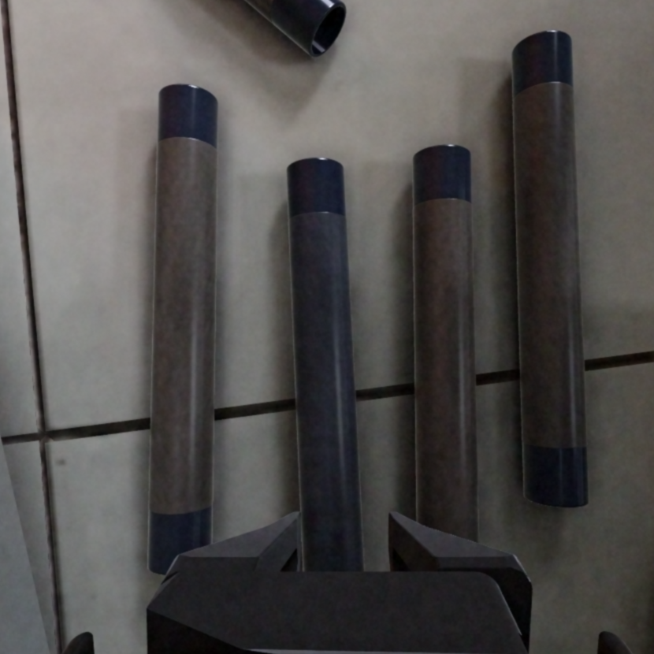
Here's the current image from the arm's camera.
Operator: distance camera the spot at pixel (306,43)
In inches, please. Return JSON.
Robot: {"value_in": 8.1}
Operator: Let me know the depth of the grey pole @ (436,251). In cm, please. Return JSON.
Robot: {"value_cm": 18.9}
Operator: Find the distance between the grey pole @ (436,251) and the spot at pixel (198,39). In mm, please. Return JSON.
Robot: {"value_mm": 145}
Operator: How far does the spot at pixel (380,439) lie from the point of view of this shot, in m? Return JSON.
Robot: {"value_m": 0.208}
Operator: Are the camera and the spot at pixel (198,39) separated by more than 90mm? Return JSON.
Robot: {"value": true}
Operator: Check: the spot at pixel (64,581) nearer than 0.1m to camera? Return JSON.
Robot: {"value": false}
